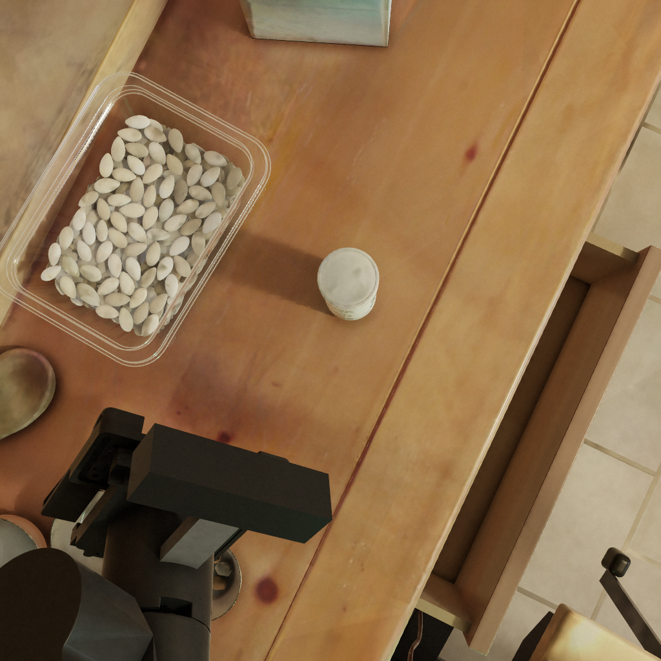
Of the point at (160, 372) and the point at (539, 543), which lies nearer to the camera? Format: JSON
=> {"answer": "point at (160, 372)"}
Of the point at (660, 472) and the point at (350, 40), which lies nearer to the camera? Format: JSON
=> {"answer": "point at (350, 40)"}
How far is it from the point at (479, 407) over to the point at (160, 372)? Answer in centimeters. Format: JSON
=> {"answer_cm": 25.4}
Please tell me the depth of the point at (168, 297) as seen from the camera. Answer in centimeters. Format: JSON
=> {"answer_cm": 55.5}
How far is the point at (479, 407) from me, looking through this camera? Answer in centimeters. Format: JSON
=> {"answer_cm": 57.3}
